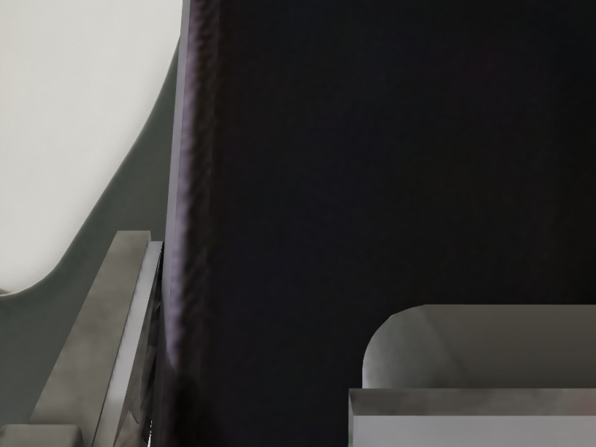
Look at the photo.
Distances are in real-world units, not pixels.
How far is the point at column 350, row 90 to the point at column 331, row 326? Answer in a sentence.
The estimated distance from the point at column 331, row 326 to the point at column 350, row 90 is 1.2 inches.

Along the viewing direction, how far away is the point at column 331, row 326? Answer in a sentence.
The point at column 331, row 326 sits 3.9 inches from the camera.

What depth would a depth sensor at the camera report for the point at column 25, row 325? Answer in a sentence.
The z-distance from the camera to the point at column 25, row 325 is 9.9 inches.

